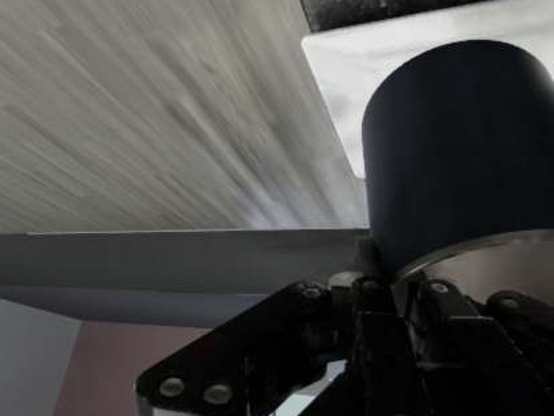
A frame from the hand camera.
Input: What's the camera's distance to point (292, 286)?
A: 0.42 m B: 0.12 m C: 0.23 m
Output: B
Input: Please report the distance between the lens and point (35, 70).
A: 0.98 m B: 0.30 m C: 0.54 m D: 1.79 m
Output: D
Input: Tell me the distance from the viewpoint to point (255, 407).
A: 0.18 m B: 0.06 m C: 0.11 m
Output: C
